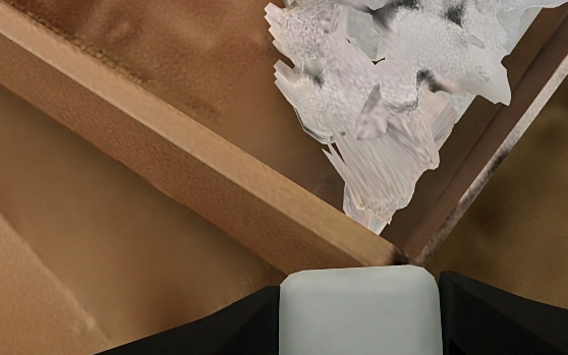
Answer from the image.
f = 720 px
which one is more distant the point at (x=120, y=118) or the point at (x=52, y=195) The point at (x=52, y=195).
i need the depth for the point at (x=151, y=189) Close to 9.9 in.
Say how far the point at (x=392, y=141) is from the point at (x=52, y=195). My estimate is 4.7 in.
Which of the point at (x=392, y=141) and the point at (x=236, y=38) is the camera farther from? The point at (x=236, y=38) is more distant.
How far is the point at (x=120, y=118) to the point at (x=230, y=186)? Roughly 1.5 in.
how far away is the point at (x=230, y=186) from the camera in this shot 7.5 in.
what depth is the point at (x=60, y=45) at Close to 7.4 in.
